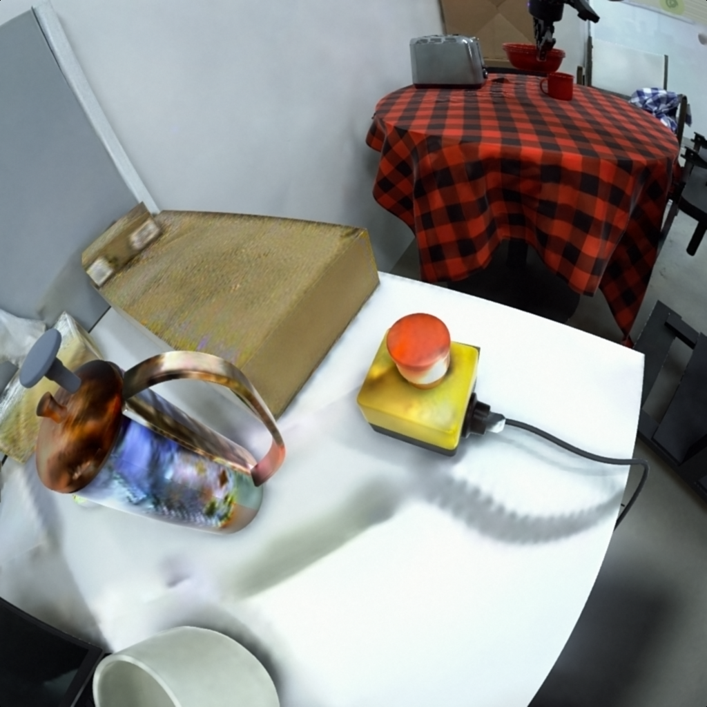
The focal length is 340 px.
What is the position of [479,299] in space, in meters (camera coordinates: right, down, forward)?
(0.130, -0.055, 0.336)

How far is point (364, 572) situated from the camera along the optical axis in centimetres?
21.6

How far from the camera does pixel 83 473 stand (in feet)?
0.409

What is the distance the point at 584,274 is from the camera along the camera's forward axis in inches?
23.28

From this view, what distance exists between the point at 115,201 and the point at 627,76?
87.20 inches

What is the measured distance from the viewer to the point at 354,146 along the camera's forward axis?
3.258 ft

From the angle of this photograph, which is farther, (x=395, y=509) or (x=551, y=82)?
(x=551, y=82)

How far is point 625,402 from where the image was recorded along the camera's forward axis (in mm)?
234

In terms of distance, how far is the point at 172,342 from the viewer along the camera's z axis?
0.953ft

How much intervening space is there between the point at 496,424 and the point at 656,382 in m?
1.179

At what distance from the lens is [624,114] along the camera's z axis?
0.604m

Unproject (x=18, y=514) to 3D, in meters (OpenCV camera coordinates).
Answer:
(-0.515, 0.248, 0.305)

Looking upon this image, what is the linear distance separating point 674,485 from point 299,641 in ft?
3.855

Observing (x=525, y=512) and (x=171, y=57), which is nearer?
(x=525, y=512)

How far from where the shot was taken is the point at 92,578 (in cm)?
24.0

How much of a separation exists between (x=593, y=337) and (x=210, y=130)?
0.772 metres

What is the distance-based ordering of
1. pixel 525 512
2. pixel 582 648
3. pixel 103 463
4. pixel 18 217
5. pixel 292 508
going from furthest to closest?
pixel 582 648 > pixel 18 217 > pixel 292 508 > pixel 525 512 > pixel 103 463
